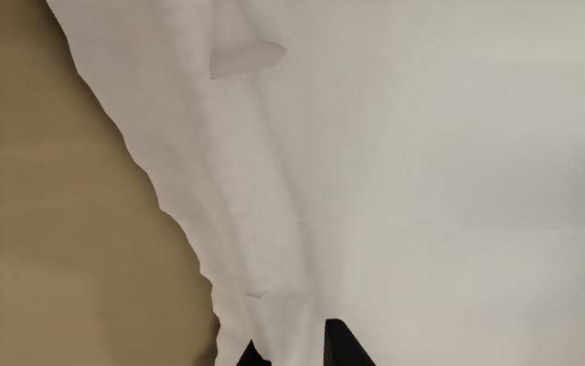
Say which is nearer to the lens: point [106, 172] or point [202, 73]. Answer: point [202, 73]
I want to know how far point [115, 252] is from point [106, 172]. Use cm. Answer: 2.0 cm
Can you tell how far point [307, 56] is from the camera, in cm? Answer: 8.5 cm
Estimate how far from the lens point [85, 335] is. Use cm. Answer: 13.3 cm
